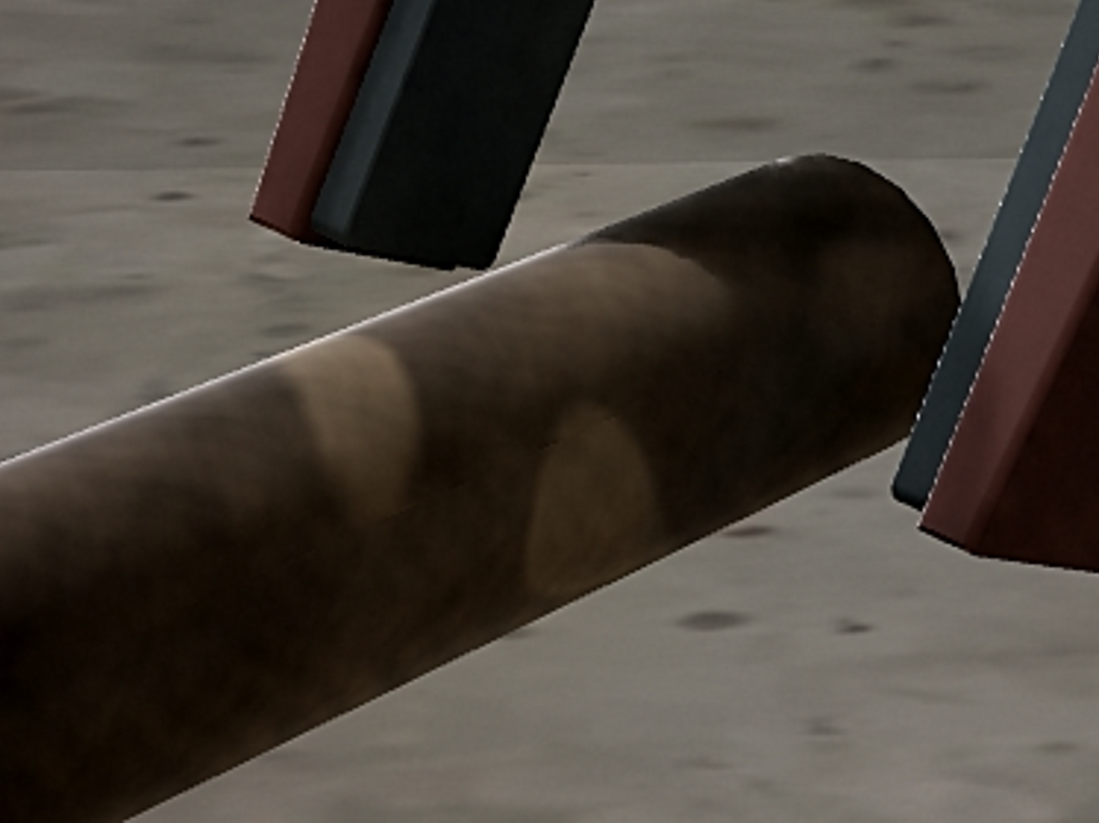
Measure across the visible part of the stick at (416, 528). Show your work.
Real size ≈ 2.2 cm
Endpoints: (340, 332), (466, 655)
Apparent size = √((466 − 340)² + (655 − 332)²) = 347 px
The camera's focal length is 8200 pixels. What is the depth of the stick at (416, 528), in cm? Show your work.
Distance from the camera = focal length × real size / apparent size = 8200 × 2.2 / 347 = 52.0 cm
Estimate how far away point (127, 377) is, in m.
1.740
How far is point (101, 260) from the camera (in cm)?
183.4
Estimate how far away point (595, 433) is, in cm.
51.6
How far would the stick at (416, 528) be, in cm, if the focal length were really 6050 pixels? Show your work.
Distance from the camera = focal length × real size / apparent size = 6050 × 2.2 / 347 = 38.4 cm
